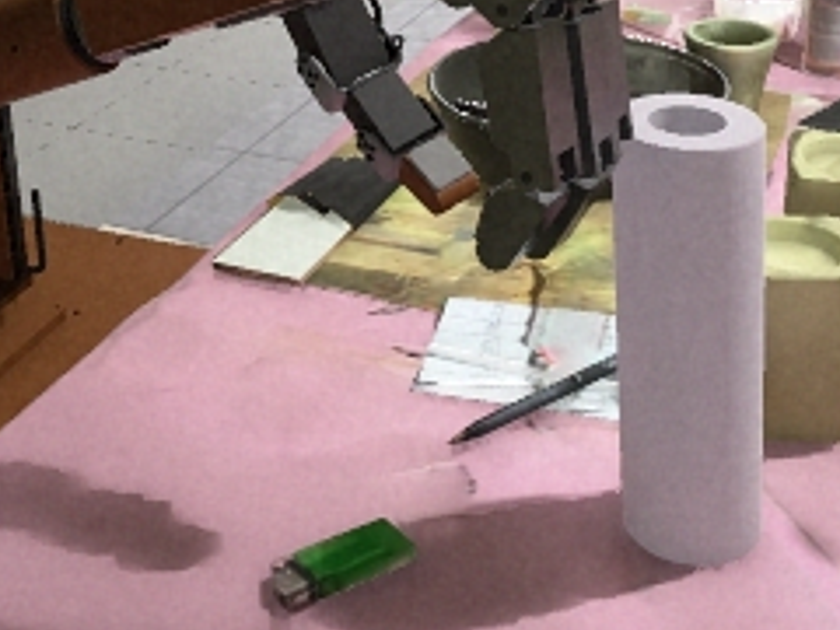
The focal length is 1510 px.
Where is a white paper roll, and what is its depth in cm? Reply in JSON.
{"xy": [701, 229], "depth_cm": 67.2}
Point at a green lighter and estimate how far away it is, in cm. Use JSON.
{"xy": [309, 582], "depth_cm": 71.7}
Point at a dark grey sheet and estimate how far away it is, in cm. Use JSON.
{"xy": [355, 187], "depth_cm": 111.1}
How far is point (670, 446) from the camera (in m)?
0.72
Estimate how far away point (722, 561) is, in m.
0.74
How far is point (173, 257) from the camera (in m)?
1.88
